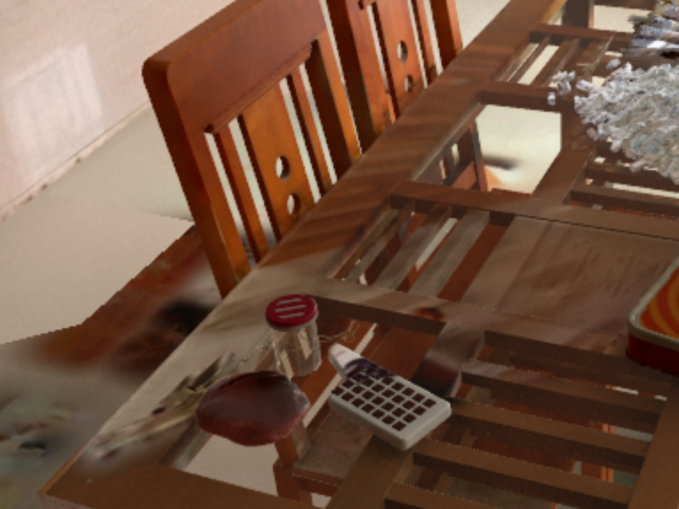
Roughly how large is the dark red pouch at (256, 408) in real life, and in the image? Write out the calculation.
Real size ≈ 12.6 cm
Edge pixels: (195, 408), (309, 408)
Size in pixels = 309 - 195 = 114 px
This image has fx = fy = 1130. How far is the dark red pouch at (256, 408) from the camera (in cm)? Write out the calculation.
Distance = focal length * real size / size in pixels = 1130 * 12.6 / 114 = 124.9 cm
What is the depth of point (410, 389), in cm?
127.8
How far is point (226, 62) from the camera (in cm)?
150.5
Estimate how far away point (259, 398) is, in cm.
124.3
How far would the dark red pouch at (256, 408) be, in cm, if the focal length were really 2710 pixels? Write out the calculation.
Distance = focal length * real size / size in pixels = 2710 * 12.6 / 114 = 299.5 cm
